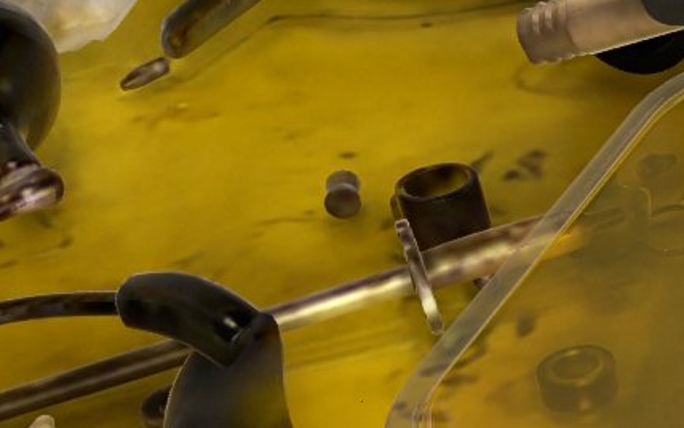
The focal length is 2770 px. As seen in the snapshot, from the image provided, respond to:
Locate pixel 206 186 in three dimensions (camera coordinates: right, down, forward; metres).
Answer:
(-0.023, -0.005, 0.470)

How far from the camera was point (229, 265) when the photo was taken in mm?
444

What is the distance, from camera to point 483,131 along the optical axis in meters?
0.467

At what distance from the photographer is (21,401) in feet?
1.346

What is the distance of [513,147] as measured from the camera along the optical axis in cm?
46.0

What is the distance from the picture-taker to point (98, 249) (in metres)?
0.458

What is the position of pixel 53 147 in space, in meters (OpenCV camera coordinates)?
(-0.051, -0.012, 0.494)

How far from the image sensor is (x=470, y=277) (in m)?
0.408

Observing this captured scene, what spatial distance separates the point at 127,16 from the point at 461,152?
0.102 metres

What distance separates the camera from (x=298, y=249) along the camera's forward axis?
44.4 cm

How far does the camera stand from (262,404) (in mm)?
340

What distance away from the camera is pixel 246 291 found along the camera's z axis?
0.436m

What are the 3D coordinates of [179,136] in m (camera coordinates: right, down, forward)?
(-0.028, -0.014, 0.488)
